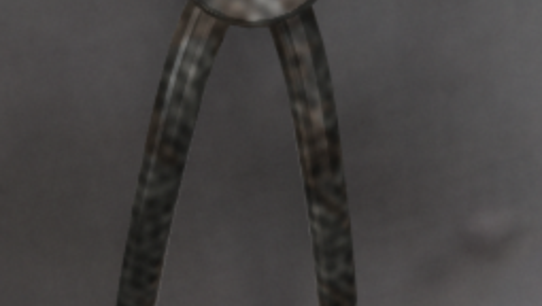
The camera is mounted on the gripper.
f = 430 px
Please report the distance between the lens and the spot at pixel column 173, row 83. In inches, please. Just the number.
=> 2.2
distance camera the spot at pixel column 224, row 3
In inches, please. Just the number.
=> 2.0
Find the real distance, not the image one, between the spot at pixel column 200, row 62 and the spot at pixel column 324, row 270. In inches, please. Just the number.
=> 1.5
